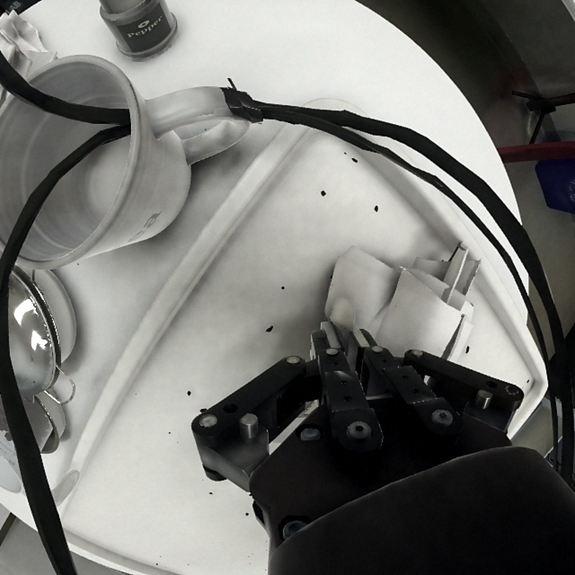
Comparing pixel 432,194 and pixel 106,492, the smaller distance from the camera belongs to pixel 432,194.
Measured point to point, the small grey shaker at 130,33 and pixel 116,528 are 51.9 centimetres apart.
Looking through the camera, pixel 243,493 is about 23.3 centimetres away.
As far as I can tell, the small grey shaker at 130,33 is 10.1 centimetres from the camera.
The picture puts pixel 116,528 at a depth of 23.5 centimetres.
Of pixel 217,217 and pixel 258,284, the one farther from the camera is pixel 258,284.
